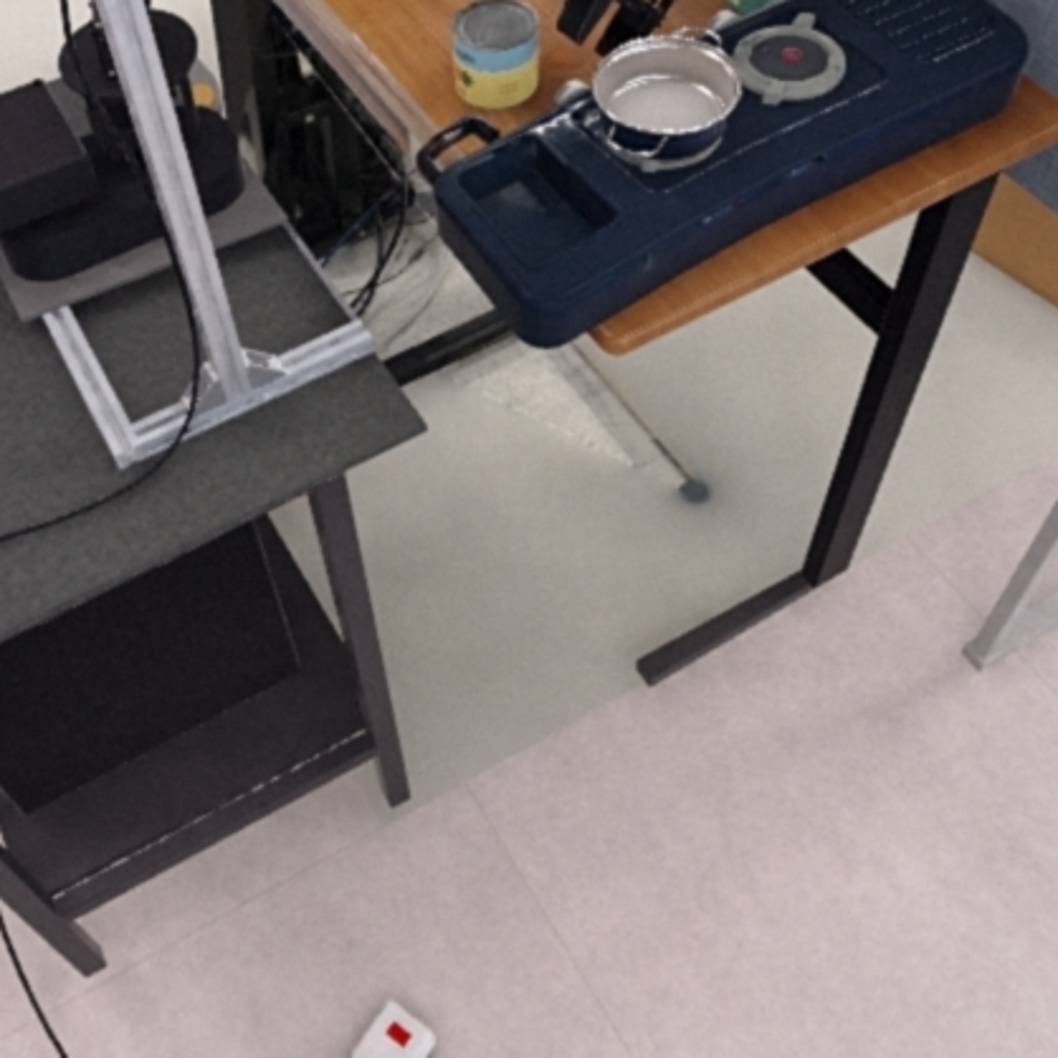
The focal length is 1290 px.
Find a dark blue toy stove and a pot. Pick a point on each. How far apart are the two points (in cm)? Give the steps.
Dark blue toy stove: at (535, 239), depth ≈ 89.8 cm
Pot: at (679, 82), depth ≈ 91.5 cm
Difference in the image plane ≈ 15.5 cm
Depth difference = 91.5 − 89.8 = 1.7 cm
Total distance = √(difference in the image plane² + depth difference²) = √(15.5² + 1.7²) = 15.6 cm
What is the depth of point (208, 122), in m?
1.006
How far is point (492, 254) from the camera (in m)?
0.851
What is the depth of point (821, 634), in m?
1.452
